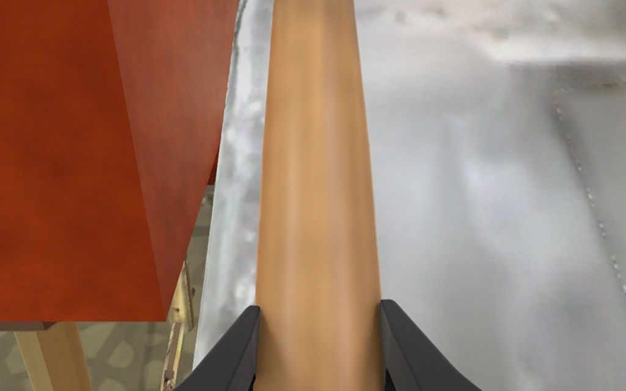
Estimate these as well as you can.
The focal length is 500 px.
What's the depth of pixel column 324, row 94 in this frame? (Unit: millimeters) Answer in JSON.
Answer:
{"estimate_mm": 132}
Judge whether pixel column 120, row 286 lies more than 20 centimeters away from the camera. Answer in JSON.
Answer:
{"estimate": true}
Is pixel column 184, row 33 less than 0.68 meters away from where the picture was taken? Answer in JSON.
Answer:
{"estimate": true}
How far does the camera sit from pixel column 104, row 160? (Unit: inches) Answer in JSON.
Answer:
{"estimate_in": 9.9}
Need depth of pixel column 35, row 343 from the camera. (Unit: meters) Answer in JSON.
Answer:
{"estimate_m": 0.411}
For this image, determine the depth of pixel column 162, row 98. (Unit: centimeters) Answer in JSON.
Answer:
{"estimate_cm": 30.5}
